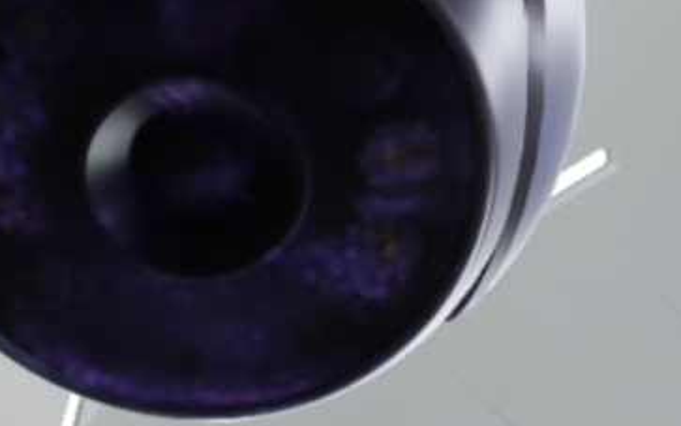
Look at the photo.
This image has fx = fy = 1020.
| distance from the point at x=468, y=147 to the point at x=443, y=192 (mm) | 6 |
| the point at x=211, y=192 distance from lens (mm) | 117 |
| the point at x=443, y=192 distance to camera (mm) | 116 |
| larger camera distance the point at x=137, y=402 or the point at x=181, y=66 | point at x=137, y=402 |
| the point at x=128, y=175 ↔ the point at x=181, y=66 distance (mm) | 17 |
